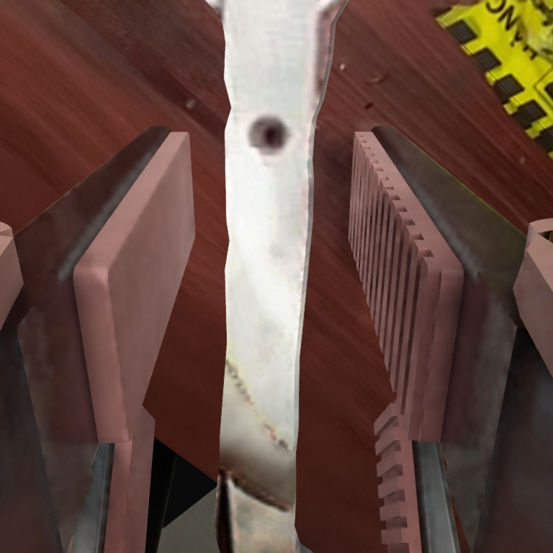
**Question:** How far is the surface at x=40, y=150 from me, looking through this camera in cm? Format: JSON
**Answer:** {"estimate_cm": 28.7}

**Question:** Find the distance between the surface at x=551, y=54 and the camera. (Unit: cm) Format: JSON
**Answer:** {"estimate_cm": 26.8}

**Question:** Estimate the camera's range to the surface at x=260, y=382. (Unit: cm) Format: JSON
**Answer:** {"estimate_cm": 12.4}

